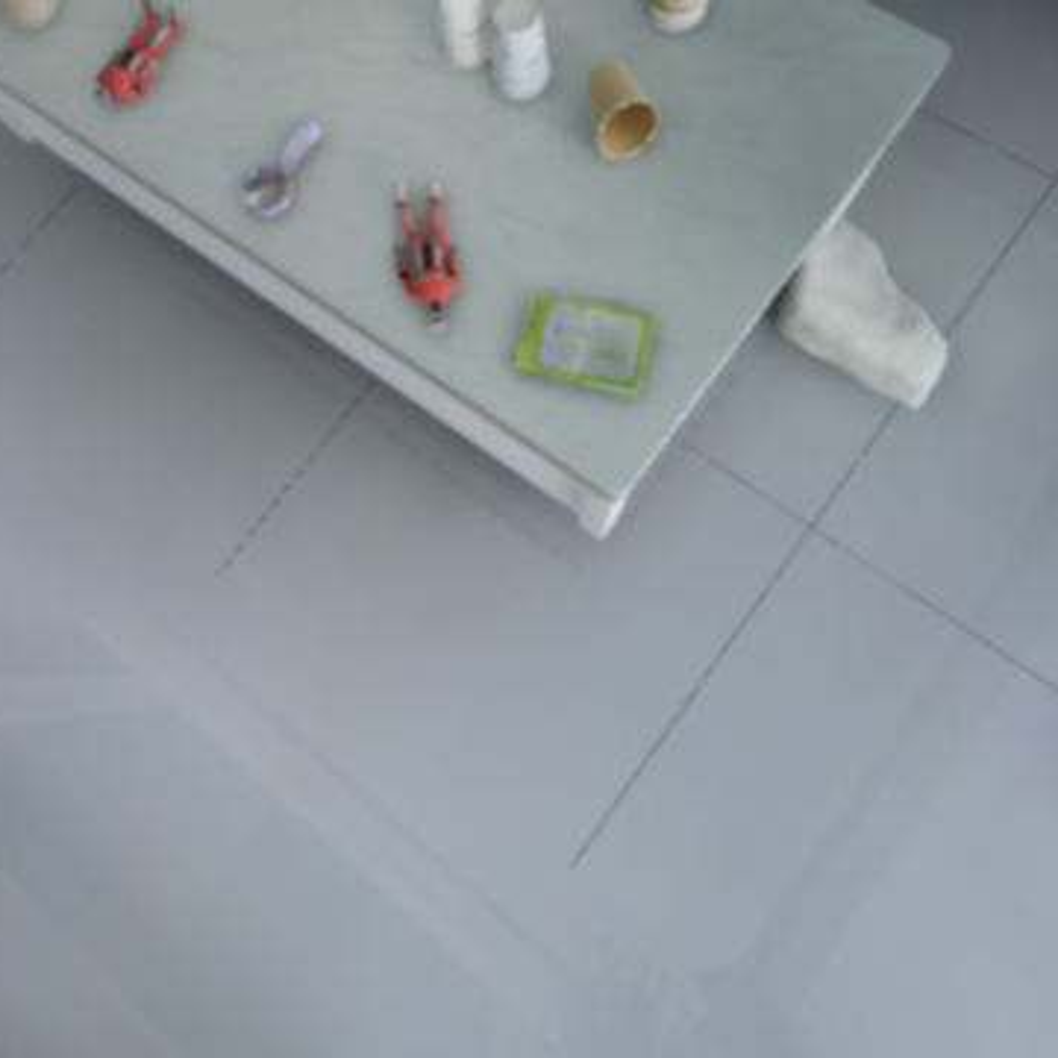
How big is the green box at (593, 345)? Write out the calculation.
True size ≈ 14.0 cm
Opposite edges: (523, 332), (645, 356)
Size in the image = √((645 − 523)² + (356 − 332)²) = 124 px
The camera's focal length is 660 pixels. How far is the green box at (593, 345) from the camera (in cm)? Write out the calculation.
Distance from the camera = focal length × true size / size in the image = 660 × 14.0 / 124 = 74.5 cm
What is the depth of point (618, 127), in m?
0.802
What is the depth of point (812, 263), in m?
1.086
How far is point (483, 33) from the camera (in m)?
0.804
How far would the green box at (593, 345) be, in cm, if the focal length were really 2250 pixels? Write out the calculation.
Distance from the camera = focal length × true size / size in the image = 2250 × 14.0 / 124 = 254.0 cm
